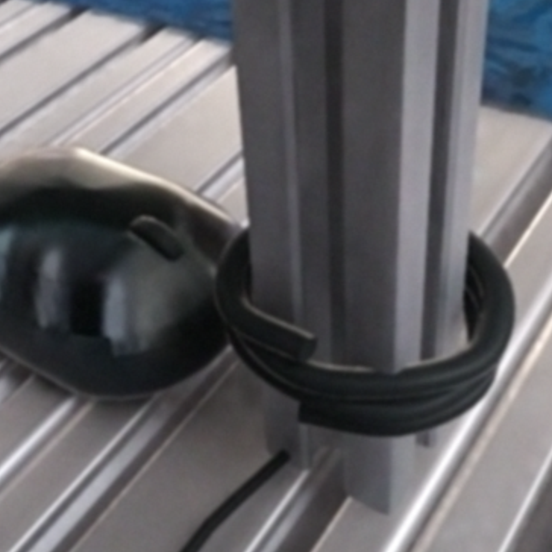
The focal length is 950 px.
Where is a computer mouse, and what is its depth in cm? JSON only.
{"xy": [103, 231], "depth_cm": 22.2}
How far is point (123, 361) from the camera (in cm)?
21.0
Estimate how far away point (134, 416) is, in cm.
21.8
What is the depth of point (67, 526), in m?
0.210
